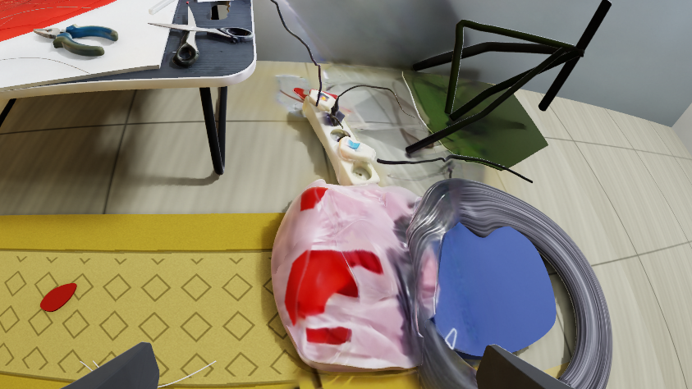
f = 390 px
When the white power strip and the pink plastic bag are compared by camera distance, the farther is the white power strip.
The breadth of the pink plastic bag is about 0.210 m.
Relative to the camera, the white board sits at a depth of 0.453 m.
